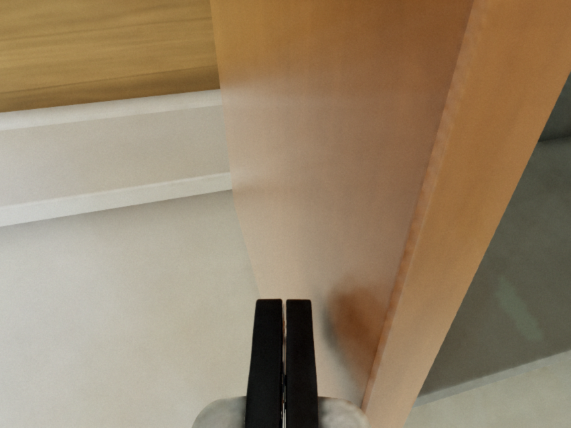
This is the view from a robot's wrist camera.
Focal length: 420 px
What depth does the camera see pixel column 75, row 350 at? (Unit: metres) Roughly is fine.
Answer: 0.31m
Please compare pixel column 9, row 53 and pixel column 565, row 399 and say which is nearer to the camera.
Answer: pixel column 565, row 399
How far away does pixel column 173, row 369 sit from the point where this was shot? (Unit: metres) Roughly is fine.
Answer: 0.30m
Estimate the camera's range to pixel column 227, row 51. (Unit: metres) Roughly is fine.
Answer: 0.20m
